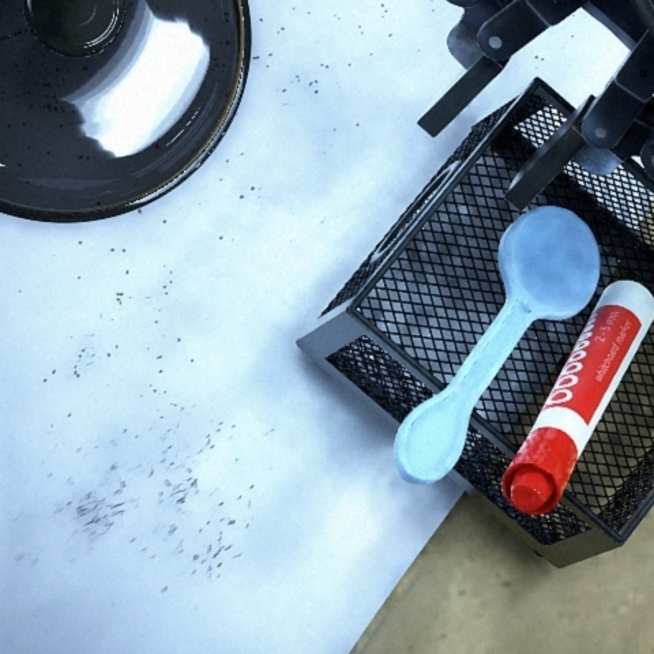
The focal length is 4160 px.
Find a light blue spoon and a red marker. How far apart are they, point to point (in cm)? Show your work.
Light blue spoon: at (540, 256), depth ≈ 131.5 cm
Red marker: at (617, 333), depth ≈ 129.4 cm
Offset across the image ≈ 3.4 cm
Depth offset = 131.5 - 129.4 = 2.1 cm
Distance = sqrt(offset across the image^2 + depth offset^2) = sqrt(3.4^2 + 2.1^2) = 4.0 cm
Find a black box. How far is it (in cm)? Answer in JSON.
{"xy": [605, 225], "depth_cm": 133.6}
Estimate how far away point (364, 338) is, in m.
1.309
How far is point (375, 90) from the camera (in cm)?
132.3
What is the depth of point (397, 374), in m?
1.262
